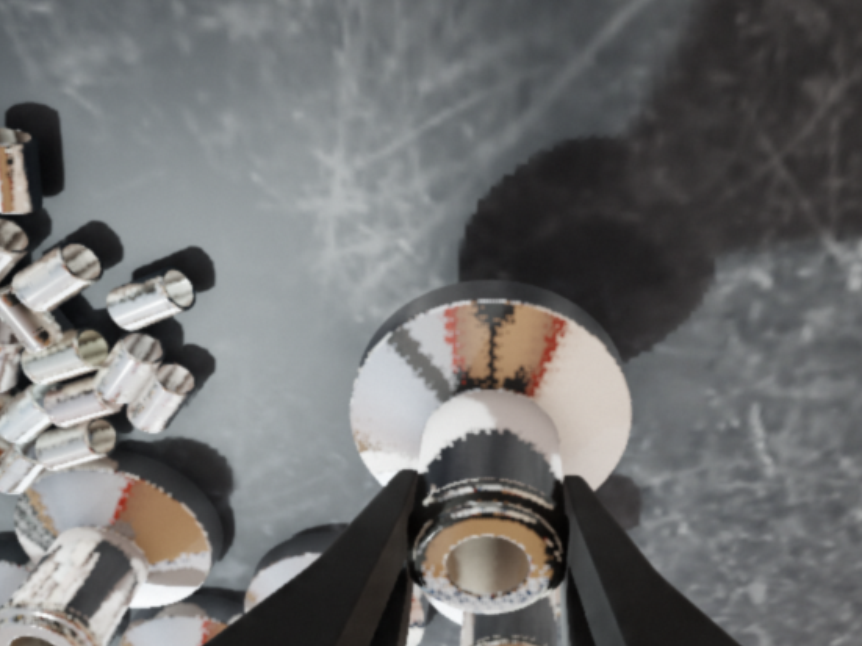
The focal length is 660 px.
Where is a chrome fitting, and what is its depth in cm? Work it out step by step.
Position in the image: (446, 391)
Opposite edges: (411, 579), (546, 289)
Size in the image = √((546 - 411)² + (579 - 289)²) = 320 px
True size ≈ 5.5 cm
Depth = focal length · true size / size in the image = 660 · 5.5 / 320 = 11.3 cm
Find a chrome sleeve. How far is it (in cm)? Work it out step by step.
Position in the image: (36, 327)
Opposite edges: (6, 285), (54, 344)
Size in the image = √((54 - 6)² + (344 - 285)²) = 76 px
True size ≈ 1.9 cm
Depth = focal length · true size / size in the image = 660 · 1.9 / 76 = 16.5 cm
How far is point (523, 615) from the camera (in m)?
0.169
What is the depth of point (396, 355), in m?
0.122
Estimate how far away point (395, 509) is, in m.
0.095
